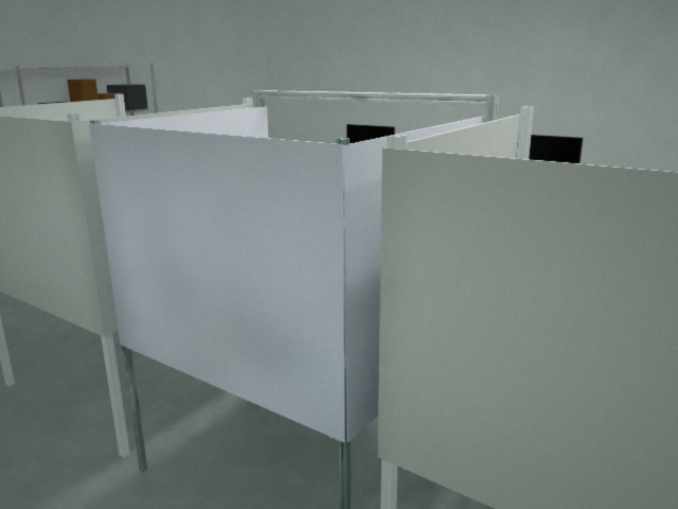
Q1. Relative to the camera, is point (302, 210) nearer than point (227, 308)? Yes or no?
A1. yes

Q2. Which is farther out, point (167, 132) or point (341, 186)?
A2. point (167, 132)

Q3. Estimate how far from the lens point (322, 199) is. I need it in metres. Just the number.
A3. 1.73

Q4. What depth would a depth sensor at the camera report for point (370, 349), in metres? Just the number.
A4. 1.97

